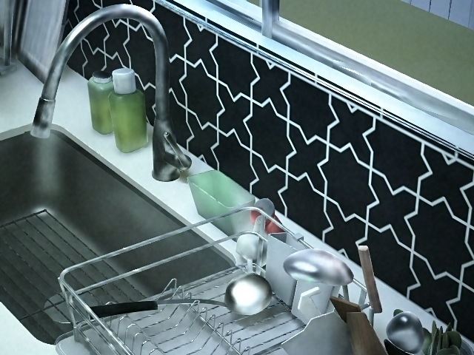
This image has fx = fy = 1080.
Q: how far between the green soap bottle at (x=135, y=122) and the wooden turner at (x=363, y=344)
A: 102 centimetres
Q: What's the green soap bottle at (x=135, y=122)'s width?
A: 7 centimetres
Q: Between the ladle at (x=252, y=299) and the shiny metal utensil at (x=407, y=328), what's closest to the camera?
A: the shiny metal utensil
